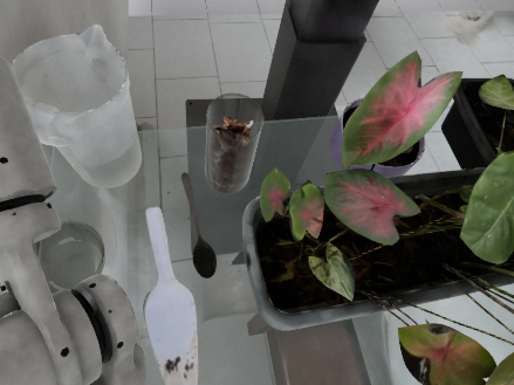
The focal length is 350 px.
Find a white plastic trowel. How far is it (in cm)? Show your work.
Pixel: (163, 320)
Edges: (143, 310), (194, 304)
Size in pixels = √((194 − 143)² + (310 − 304)²) = 51 px
True size ≈ 7.2 cm
Distance = focal length × true size / size in pixels = 350 × 7.2 / 51 = 49.4 cm
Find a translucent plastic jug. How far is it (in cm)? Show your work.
Pixel: (93, 94)
Edges: (58, 36), (114, 186)
Size in pixels = √((114 − 58)² + (186 − 36)²) = 160 px
True size ≈ 23.9 cm
Distance = focal length × true size / size in pixels = 350 × 23.9 / 160 = 52.3 cm
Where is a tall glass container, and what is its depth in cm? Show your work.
Pixel: (221, 165)
Edges: (206, 142), (257, 143)
Size in pixels = √((257 − 206)² + (143 − 142)²) = 51 px
True size ≈ 7.5 cm
Distance = focal length × true size / size in pixels = 350 × 7.5 / 51 = 51.5 cm
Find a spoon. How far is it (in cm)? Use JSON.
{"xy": [203, 262], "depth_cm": 53.9}
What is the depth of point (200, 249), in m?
0.547
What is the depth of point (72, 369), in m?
0.190
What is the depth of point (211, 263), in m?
0.537
